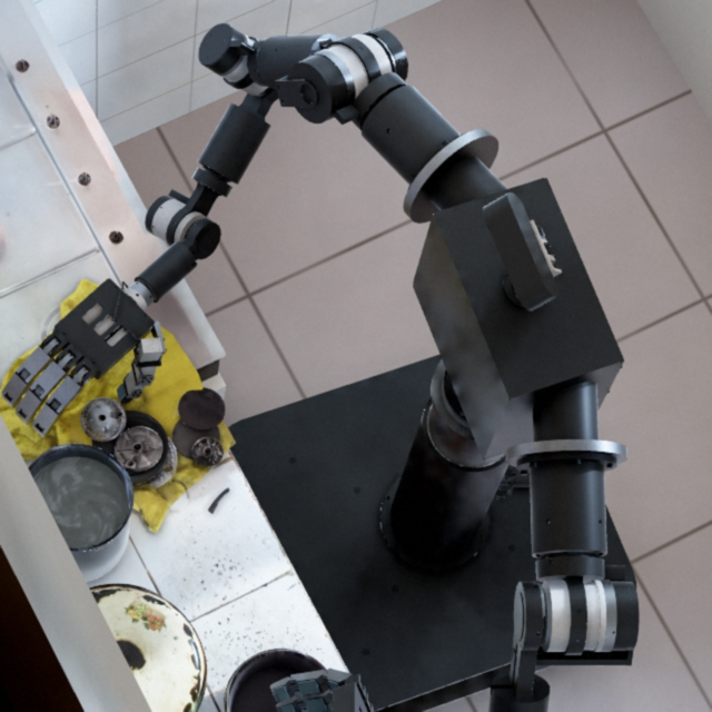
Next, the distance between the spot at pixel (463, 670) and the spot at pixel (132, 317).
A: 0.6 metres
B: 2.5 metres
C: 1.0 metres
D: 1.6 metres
C: 1.0 metres

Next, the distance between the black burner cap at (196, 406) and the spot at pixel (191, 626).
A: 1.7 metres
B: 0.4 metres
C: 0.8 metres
B: 0.4 metres

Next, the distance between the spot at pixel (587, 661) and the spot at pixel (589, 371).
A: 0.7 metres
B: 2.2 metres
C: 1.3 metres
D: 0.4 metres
D: 0.4 metres

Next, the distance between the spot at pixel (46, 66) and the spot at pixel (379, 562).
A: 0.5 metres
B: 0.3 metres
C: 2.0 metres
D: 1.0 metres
D: 1.0 metres

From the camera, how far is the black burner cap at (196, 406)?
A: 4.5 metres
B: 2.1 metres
A: 4.5 metres

